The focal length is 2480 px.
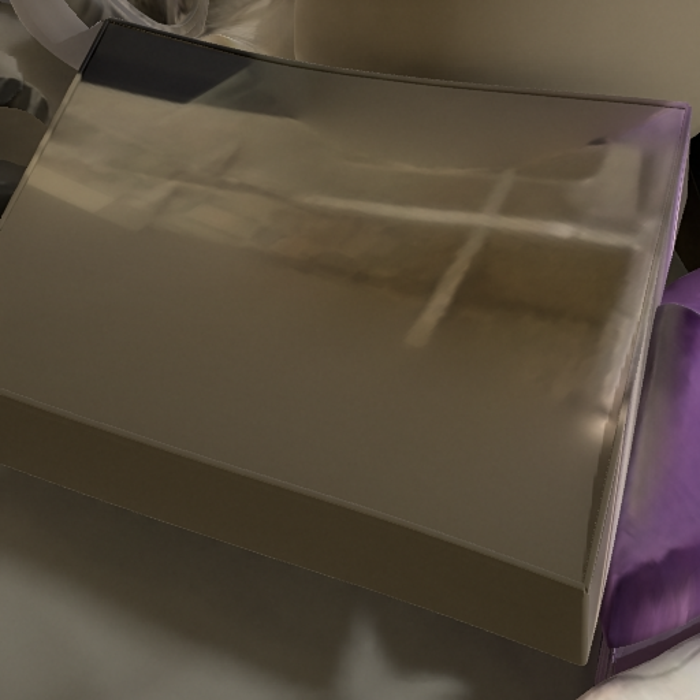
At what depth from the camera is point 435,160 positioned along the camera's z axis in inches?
26.95

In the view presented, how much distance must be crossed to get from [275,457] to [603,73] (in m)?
0.16

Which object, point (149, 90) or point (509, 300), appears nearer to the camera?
point (509, 300)

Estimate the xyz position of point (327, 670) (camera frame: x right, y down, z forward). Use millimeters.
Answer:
(-6, 88, 678)

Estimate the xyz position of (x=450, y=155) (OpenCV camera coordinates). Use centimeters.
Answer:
(2.8, -5.4, 68.5)

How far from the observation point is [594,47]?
69.8cm

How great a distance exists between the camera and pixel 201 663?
2.218ft

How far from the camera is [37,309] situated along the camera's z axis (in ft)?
2.19

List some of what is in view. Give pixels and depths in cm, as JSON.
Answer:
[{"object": "beige-brown box", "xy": [244, 373], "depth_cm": 64.4}]

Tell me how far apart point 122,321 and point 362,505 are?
0.302ft

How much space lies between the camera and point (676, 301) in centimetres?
69.6

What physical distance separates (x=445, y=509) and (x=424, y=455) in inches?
0.69

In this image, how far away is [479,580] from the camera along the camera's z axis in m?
0.61

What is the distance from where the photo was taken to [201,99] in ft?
2.36

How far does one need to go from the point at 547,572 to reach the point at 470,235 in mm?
109

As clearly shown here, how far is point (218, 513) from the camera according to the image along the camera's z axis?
64.1cm
